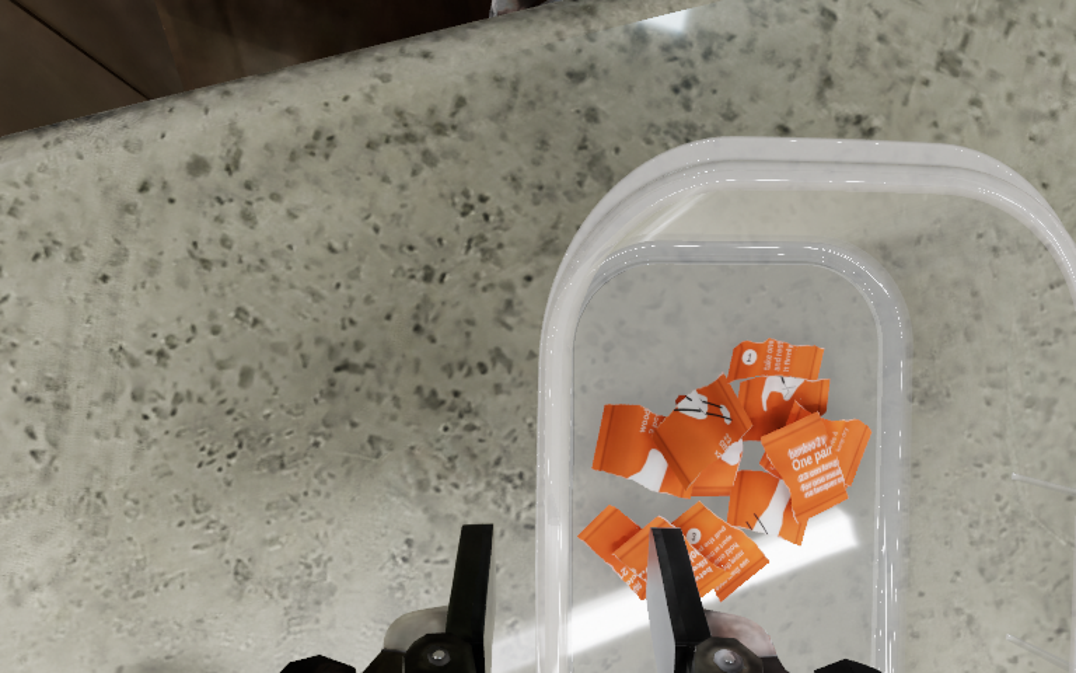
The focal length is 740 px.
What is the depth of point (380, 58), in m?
0.20
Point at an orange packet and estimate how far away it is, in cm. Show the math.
Location: (806, 442)
Edge pixels: (783, 478), (836, 455)
Size in pixels = √((836 - 783)² + (478 - 455)²) = 58 px
Real size ≈ 1.6 cm
Distance = focal length · real size / size in pixels = 740 · 1.6 / 58 = 20.4 cm
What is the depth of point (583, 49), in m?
0.20
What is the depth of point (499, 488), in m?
0.21
